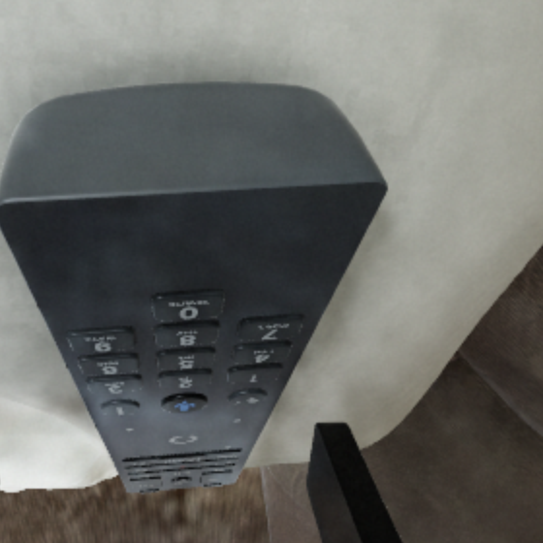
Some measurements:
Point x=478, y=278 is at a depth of 13.9 centimetres.
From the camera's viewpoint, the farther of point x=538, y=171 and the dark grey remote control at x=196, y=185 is point x=538, y=171.
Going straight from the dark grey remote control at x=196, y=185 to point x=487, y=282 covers 12.7 centimetres.
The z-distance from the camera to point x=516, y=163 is 10.3 centimetres.
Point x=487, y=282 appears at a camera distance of 14.8 centimetres.
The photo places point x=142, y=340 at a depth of 6.7 centimetres.
